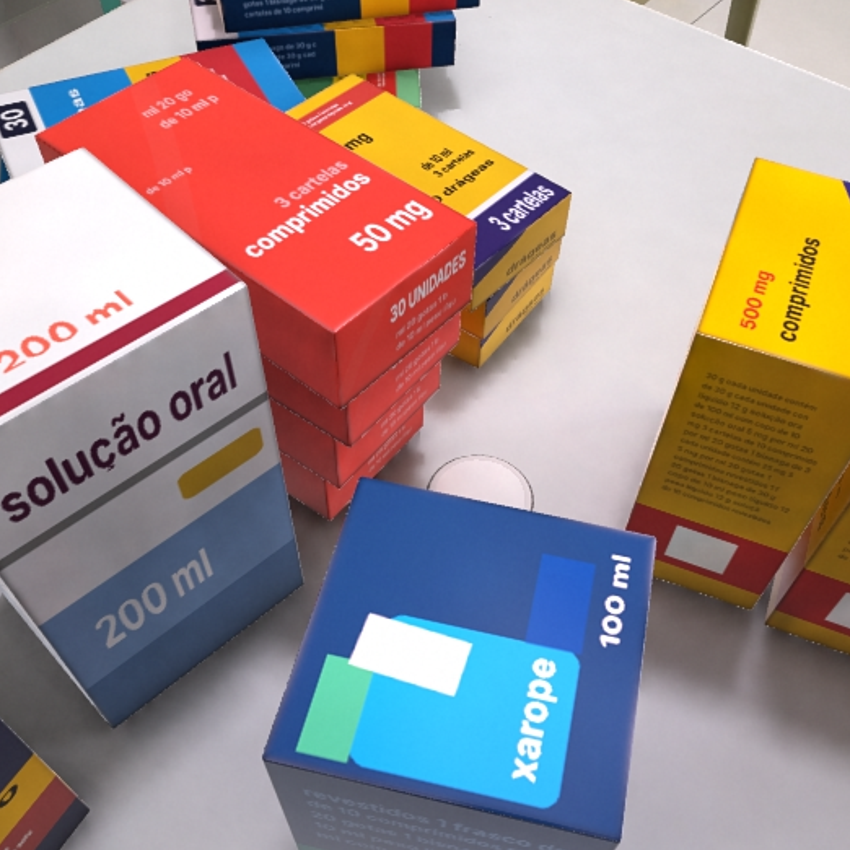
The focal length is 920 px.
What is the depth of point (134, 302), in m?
0.204
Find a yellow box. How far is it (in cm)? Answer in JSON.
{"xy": [757, 482], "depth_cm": 27.3}
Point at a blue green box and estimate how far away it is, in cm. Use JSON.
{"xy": [453, 795], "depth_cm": 15.8}
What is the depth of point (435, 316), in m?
0.265
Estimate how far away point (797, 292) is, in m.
0.248
